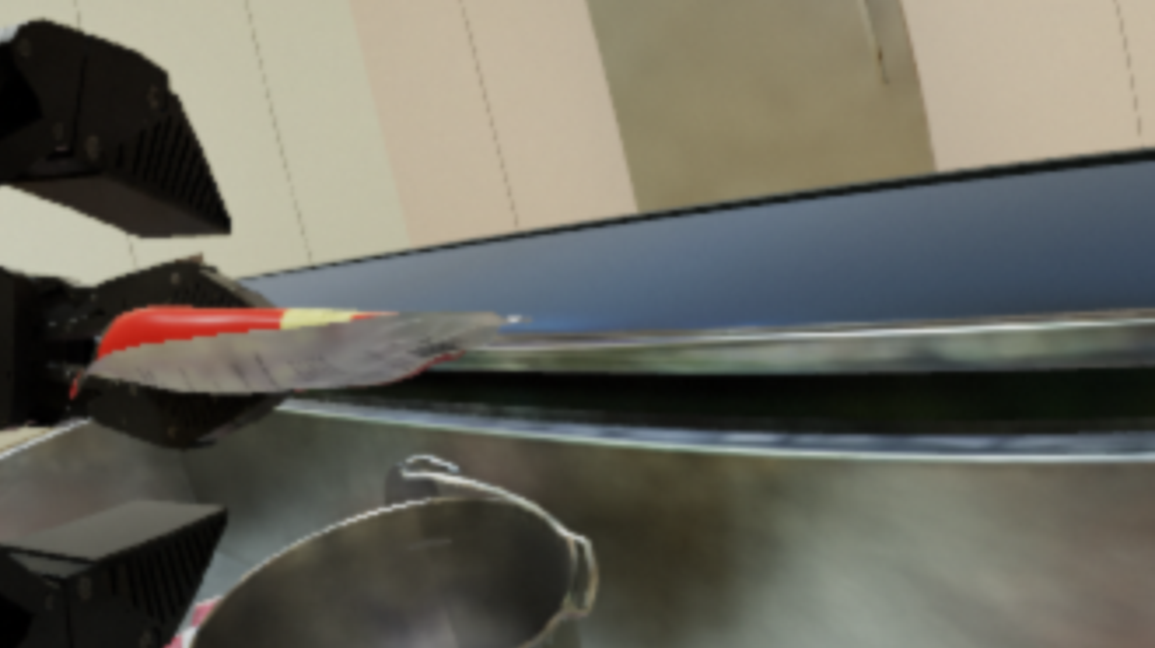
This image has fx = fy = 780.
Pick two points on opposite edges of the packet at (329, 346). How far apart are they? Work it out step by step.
Actual size ~ 15.0 cm
Edge pixels: (91, 354), (489, 341)
Size in pixels = sqrt((489 - 91)**2 + (354 - 341)**2) = 398 px
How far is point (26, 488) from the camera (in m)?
0.789
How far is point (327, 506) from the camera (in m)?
0.690
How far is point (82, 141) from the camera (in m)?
0.125
